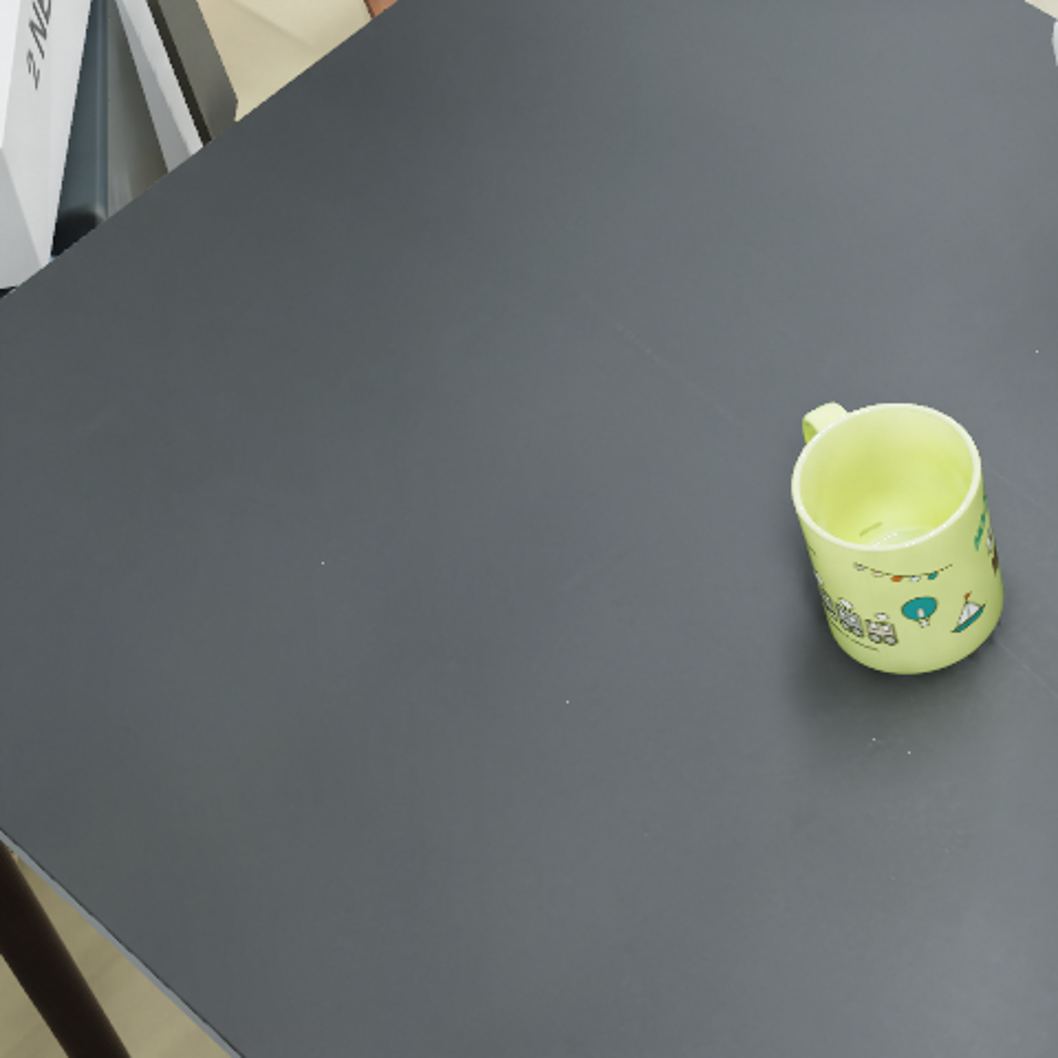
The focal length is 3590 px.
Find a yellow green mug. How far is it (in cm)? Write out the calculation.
Location: (907, 616)
Endpoints: (872, 405), (922, 671)
Span in the image = sqrt((922 - 872)^2 + (671 - 405)^2) = 271 px
True span ≈ 12.5 cm
Depth = focal length * true span / span in the image = 3590 * 12.5 / 271 = 165.6 cm
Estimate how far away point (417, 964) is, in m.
1.60
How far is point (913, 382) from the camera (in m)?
1.77
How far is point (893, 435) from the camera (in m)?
1.65
